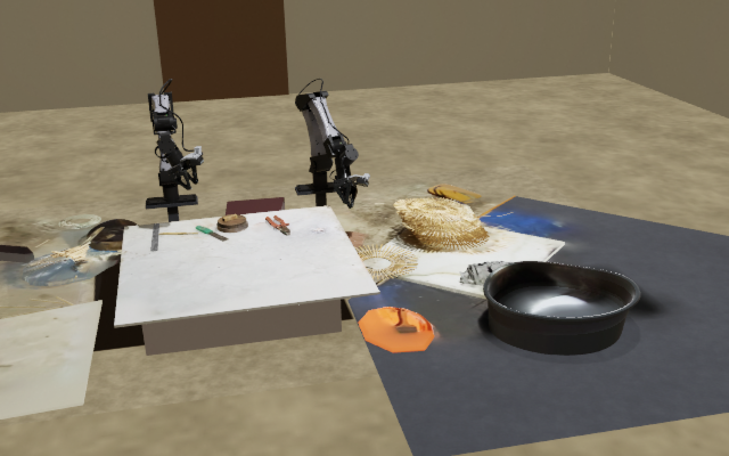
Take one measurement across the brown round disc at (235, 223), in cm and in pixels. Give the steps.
True span ≈ 11.7 cm
Edges: (216, 223), (248, 223)
Span in pixels = 248 - 216 = 32 px
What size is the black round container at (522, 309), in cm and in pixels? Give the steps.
True span ≈ 41.7 cm
Edges: (487, 300), (625, 318)
Span in pixels = √((625 - 487)² + (318 - 300)²) = 139 px
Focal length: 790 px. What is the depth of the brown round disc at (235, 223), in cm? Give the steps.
Depth = focal length × true span / span in pixels = 790 × 11.7 / 32 = 288.8 cm
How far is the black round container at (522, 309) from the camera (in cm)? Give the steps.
Depth = focal length × true span / span in pixels = 790 × 41.7 / 139 = 237.0 cm
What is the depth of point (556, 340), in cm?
238.5
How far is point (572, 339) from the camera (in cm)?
237.7
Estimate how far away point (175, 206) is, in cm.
324.8
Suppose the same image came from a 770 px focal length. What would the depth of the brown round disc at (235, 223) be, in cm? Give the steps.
Depth = focal length × true span / span in pixels = 770 × 11.7 / 32 = 281.5 cm
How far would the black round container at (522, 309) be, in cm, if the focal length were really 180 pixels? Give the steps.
Depth = focal length × true span / span in pixels = 180 × 41.7 / 139 = 54.0 cm
